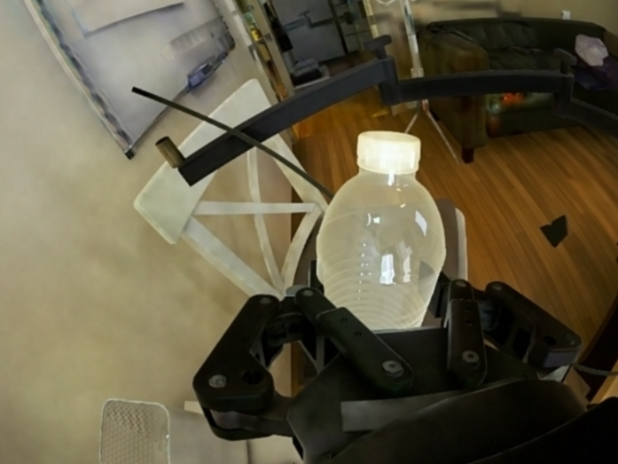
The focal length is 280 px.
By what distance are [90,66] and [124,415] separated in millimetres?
630

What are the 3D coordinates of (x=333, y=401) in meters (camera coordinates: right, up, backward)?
(0.007, -0.044, -0.064)

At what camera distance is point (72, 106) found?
0.353 m

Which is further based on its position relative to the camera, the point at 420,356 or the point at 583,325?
the point at 583,325

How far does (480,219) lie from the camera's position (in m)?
1.187

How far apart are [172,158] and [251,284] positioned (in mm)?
361

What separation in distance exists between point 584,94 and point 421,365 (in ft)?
6.251

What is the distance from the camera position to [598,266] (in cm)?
77.8

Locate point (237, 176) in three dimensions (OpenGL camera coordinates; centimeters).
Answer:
(-27.5, 21.4, -104.0)

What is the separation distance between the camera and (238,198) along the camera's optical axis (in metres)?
1.004

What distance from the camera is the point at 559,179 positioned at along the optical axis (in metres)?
1.127

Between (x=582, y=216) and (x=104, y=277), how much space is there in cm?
183.3

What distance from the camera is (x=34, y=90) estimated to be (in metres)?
0.264

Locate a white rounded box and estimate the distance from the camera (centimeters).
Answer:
[139,427], 23.0 centimeters

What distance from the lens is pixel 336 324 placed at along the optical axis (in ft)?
0.299

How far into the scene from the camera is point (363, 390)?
68 mm

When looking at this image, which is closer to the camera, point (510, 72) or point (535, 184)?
point (510, 72)

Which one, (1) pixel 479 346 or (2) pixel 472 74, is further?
(2) pixel 472 74

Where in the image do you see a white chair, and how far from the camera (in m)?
(174, 194), 0.423 m
